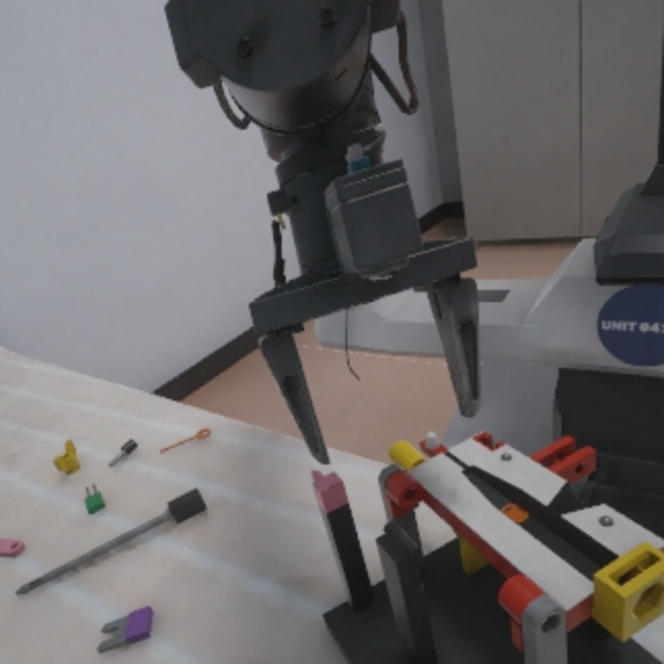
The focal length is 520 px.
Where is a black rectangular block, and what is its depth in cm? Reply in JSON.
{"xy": [192, 502], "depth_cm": 50.7}
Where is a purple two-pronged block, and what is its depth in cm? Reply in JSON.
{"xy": [138, 619], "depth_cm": 40.9}
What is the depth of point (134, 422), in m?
0.73
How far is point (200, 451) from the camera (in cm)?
62.4
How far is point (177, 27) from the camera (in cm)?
16.9
